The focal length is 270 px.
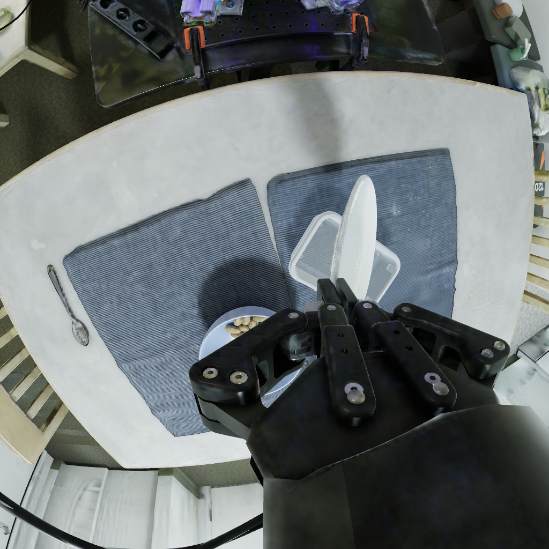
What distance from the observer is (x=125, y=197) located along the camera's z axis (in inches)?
13.30

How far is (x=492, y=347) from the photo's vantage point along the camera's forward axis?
0.08m

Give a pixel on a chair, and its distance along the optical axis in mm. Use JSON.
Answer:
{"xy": [15, 439], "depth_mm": 347}

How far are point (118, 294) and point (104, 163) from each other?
0.20 metres

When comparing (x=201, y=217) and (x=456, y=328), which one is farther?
(x=201, y=217)

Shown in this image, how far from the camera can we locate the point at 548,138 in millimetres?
689

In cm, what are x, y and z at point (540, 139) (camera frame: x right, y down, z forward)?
(117.0, -59.6, 68.7)

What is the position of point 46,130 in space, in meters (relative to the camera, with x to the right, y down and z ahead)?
(-1.040, -0.658, 0.815)

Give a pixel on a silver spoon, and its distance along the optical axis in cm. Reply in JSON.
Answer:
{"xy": [78, 334], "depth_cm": 39.5}

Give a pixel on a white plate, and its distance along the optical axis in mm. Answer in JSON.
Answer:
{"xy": [357, 232], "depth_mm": 227}

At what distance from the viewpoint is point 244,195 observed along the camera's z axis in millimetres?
360

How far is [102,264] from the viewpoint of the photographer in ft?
1.19

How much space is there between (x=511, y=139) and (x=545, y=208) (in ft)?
3.49

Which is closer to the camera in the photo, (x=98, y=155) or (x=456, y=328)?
(x=456, y=328)

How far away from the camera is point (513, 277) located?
1.657ft

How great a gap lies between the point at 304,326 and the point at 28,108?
1565mm

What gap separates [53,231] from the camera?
1.092 ft

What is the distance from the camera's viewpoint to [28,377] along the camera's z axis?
1.497ft

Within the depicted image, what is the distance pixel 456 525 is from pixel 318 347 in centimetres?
10.3

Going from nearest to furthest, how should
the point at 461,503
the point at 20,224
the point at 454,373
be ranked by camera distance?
1. the point at 461,503
2. the point at 454,373
3. the point at 20,224
